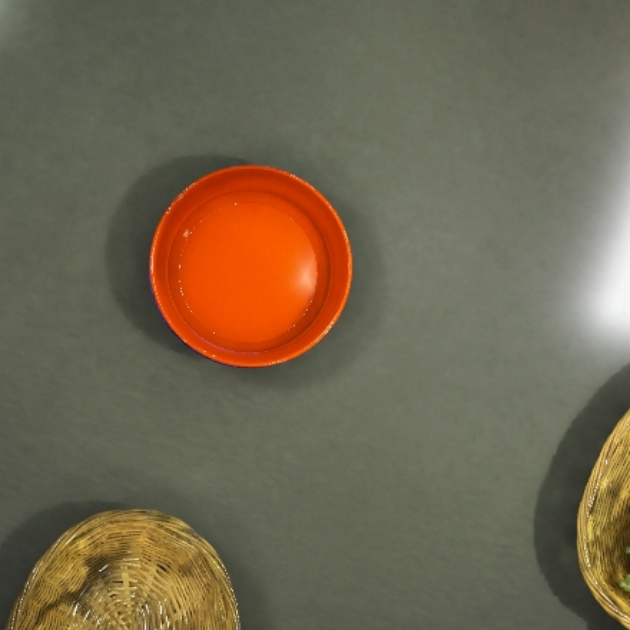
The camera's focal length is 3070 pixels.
- Not the length, the width: how wide is the orange bowl @ (254, 295) in m?
- 0.14 m
- distance from camera to the orange bowl @ (254, 295) in m?
- 2.14 m
